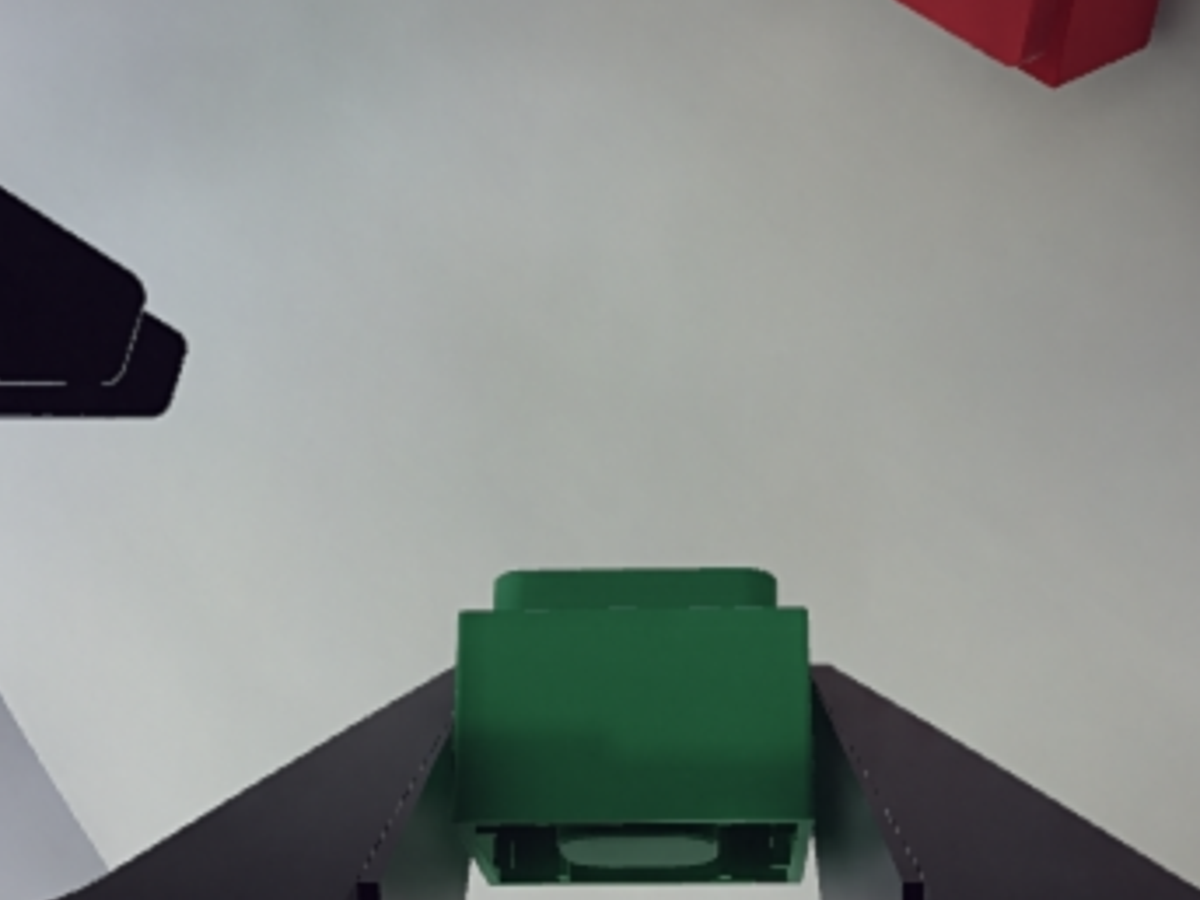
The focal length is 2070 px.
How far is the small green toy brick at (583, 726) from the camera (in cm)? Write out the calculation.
True size ≈ 3.1 cm
Opposite edges: (454, 726), (810, 726)
Apparent size = 810 − 454 = 356 px
Distance = focal length × true size ÷ apparent size = 2070 × 3.1 ÷ 356 = 18.0 cm
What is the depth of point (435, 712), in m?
0.18
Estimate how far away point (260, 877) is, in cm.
14.3
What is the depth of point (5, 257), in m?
0.19
